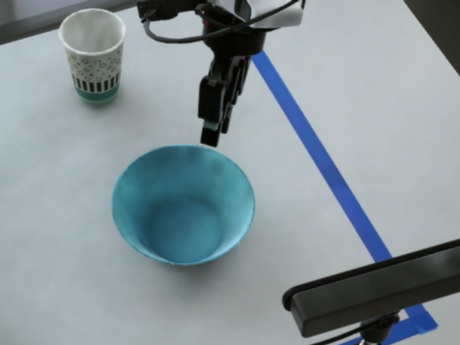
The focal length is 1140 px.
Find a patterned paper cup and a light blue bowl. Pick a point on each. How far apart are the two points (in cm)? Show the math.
Patterned paper cup: at (101, 64), depth ≈ 146.8 cm
Light blue bowl: at (183, 202), depth ≈ 145.3 cm
Offset in the image plane ≈ 20.6 cm
Depth offset = 146.8 - 145.3 = 1.5 cm
Total distance = √(offset in the image plane² + depth offset²) = √(20.6² + 1.5²) = 20.7 cm
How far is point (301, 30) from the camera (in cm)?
164.8
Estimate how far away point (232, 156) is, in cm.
150.4
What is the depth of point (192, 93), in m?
1.566
